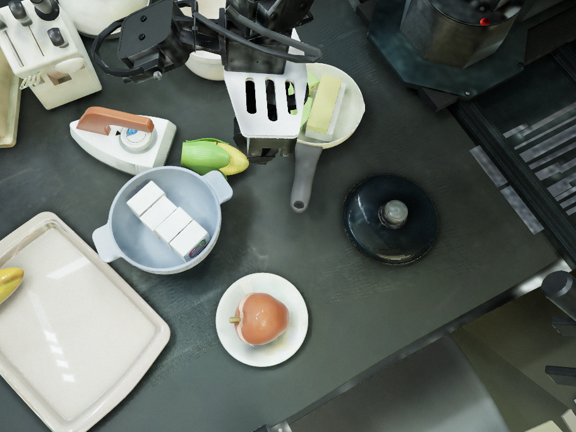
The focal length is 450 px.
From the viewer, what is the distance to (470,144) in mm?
587

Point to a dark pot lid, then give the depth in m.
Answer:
[391,224], 0.527 m

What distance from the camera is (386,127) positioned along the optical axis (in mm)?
588

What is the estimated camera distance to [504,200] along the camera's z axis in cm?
56.5

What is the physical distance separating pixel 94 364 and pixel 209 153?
10.27 inches

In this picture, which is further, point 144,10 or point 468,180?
point 468,180

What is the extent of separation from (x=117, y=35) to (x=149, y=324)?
391 mm

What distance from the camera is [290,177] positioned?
55.6 centimetres

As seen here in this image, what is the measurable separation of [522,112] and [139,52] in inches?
20.09

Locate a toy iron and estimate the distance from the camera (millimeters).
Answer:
(126,143), 517 millimeters

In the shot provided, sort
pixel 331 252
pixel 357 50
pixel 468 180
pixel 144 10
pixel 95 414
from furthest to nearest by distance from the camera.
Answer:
pixel 357 50, pixel 468 180, pixel 331 252, pixel 95 414, pixel 144 10

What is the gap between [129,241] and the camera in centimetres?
49.6

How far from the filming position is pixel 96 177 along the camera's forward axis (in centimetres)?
53.8

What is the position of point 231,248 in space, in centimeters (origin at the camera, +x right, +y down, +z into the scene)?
(-6.6, 3.8, 52.1)

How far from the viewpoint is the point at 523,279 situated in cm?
53.4

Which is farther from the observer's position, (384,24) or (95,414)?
(384,24)

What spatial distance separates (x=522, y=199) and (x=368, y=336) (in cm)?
26.2

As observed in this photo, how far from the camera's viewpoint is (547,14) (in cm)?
62.4

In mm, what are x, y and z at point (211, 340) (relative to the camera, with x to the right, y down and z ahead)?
(-84, 136, 487)
